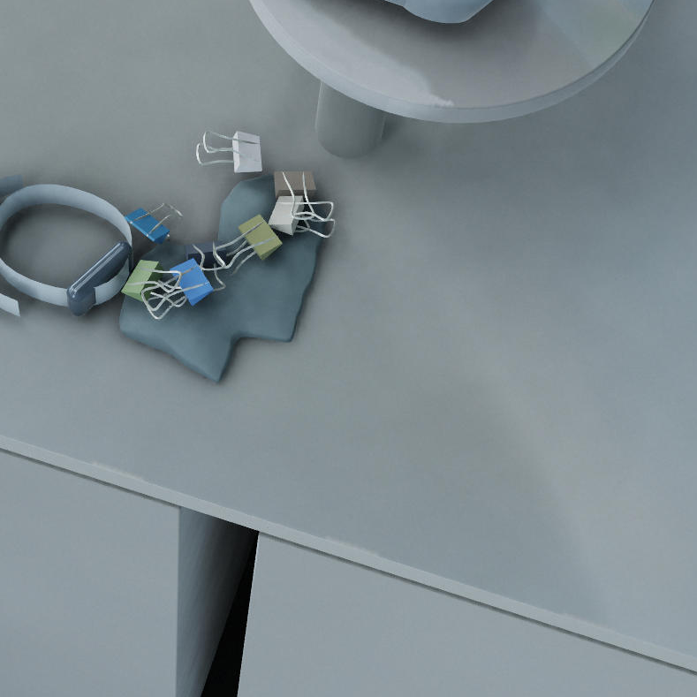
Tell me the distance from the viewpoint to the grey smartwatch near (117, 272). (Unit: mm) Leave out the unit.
971
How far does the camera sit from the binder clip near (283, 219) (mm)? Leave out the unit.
983
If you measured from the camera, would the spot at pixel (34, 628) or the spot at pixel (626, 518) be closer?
spot at pixel (626, 518)
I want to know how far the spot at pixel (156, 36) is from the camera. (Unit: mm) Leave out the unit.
1039
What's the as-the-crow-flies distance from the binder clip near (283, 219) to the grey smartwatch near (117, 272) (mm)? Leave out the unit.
81
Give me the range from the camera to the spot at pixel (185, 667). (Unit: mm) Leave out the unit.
1379
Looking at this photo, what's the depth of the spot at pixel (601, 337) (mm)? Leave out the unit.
995
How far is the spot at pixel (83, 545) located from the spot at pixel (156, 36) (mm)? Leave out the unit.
280
